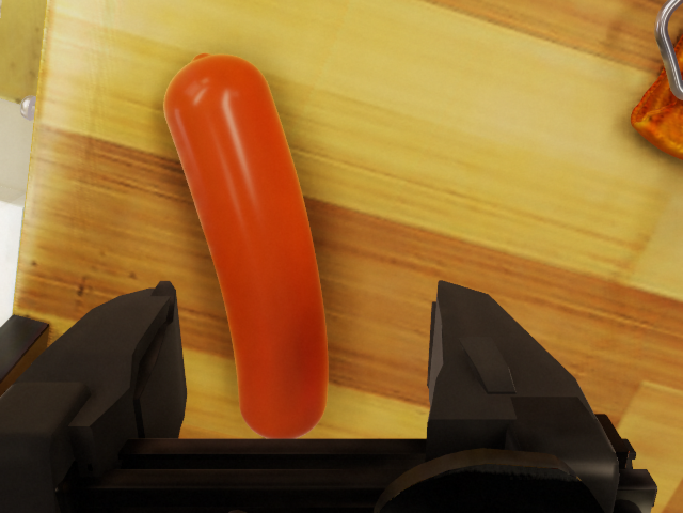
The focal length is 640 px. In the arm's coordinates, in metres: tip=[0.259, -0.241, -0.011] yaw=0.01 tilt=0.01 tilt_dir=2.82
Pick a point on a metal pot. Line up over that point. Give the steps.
Metal pot: pixel (668, 6)
Going straight down, the gripper lands at: (321, 233)
Offset right in the image: about 0.084 m
Offset up in the image: about 0.063 m
Image right, in the arm's axes = (cos(yaw), sin(yaw)) = (cos(0.01), sin(0.01)) = (1.000, 0.010)
Image up, in the arm's axes = (-sin(yaw), cos(yaw)) = (-0.010, 1.000)
Move = offset right * image right + offset up * image up = 0.084 * (1.000, 0.010) + 0.063 * (-0.010, 1.000) = (0.083, 0.064) m
New position = tip + move = (0.259, -0.241) + (0.083, 0.064) = (0.342, -0.177) m
Length of the move = sqrt(0.083^2 + 0.064^2) = 0.105 m
Lined up before moving (within 0.02 m)? 0.105 >= 0.02, so no
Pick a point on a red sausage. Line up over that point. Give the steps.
Red sausage: pixel (221, 165)
Going straight down, the gripper lands at: (321, 233)
Offset right in the image: about -0.023 m
Offset up in the image: about 0.027 m
Image right, in the arm's axes = (cos(yaw), sin(yaw)) = (cos(0.01), sin(0.01)) = (1.000, 0.010)
Image up, in the arm's axes = (-sin(yaw), cos(yaw)) = (-0.010, 1.000)
Move = offset right * image right + offset up * image up = -0.023 * (1.000, 0.010) + 0.027 * (-0.010, 1.000) = (-0.023, 0.027) m
New position = tip + move = (0.259, -0.241) + (-0.023, 0.027) = (0.236, -0.214) m
Length of the move = sqrt((-0.023)^2 + 0.027^2) = 0.035 m
Lined up before moving (within 0.02 m)? 0.035 >= 0.02, so no
